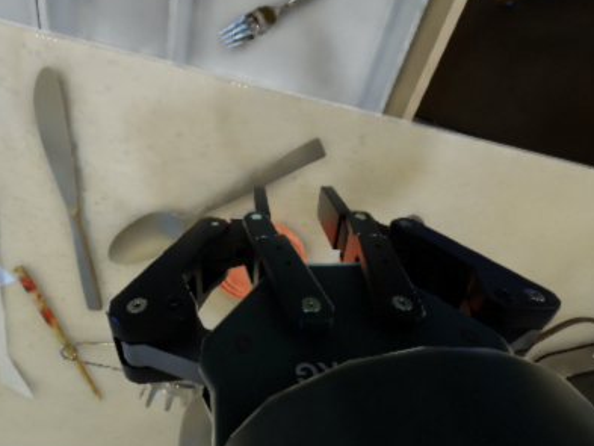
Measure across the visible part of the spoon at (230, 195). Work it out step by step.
True span ≈ 20.4 cm
Opposite edges: (107, 256), (323, 149)
Span in the image = √((323 - 107)² + (256 - 149)²) = 241 px
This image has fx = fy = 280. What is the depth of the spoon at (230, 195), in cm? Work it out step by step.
Depth = focal length × true span / span in the image = 280 × 20.4 / 241 = 23.7 cm
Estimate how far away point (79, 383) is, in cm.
34.7
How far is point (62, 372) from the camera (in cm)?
33.5
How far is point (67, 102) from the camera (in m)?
0.20
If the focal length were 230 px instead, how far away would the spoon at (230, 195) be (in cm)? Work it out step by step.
Depth = focal length × true span / span in the image = 230 × 20.4 / 241 = 19.5 cm
